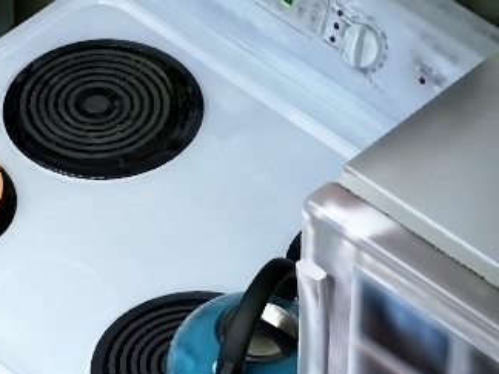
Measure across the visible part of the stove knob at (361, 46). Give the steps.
Physical span ≈ 5.3 cm
Endpoints: (360, 67), (364, 23)
Span in the image = sqrt((364 - 360)^2 + (67 - 23)^2) = 44 px
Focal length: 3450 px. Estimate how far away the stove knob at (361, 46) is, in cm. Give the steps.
Distance from the camera = focal length * physical span / span in the image = 3450 * 5.3 / 44 = 415.6 cm
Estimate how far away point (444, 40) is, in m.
3.93
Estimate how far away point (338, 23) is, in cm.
403.6
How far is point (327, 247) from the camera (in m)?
3.04
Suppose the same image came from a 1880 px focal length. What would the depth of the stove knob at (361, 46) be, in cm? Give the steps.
Distance from the camera = focal length * physical span / span in the image = 1880 * 5.3 / 44 = 226.5 cm
